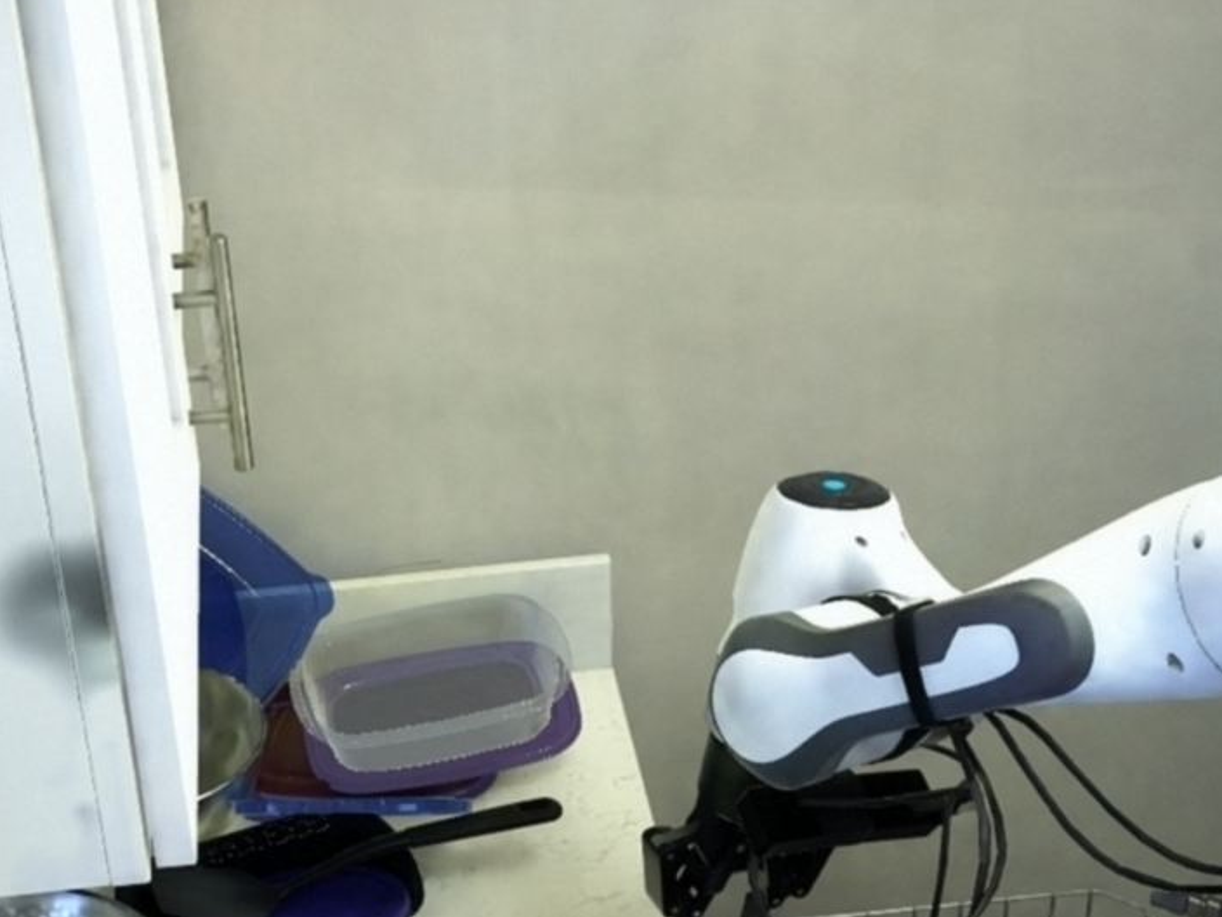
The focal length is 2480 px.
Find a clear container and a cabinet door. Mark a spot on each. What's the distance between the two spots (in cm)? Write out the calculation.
Clear container: at (427, 716), depth ≈ 203.7 cm
Cabinet door: at (151, 527), depth ≈ 113.5 cm
Gap in the image plane ≈ 18.3 cm
Depth gap = 203.7 − 113.5 = 90.2 cm
Straight-line distance = √(gap in the image plane² + depth gap²) = √(18.3² + 90.2²) = 92.0 cm
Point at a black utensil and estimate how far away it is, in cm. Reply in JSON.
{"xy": [245, 903], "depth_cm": 184.5}
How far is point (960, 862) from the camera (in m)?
2.291
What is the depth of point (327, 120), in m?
1.838
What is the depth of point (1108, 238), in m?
1.937
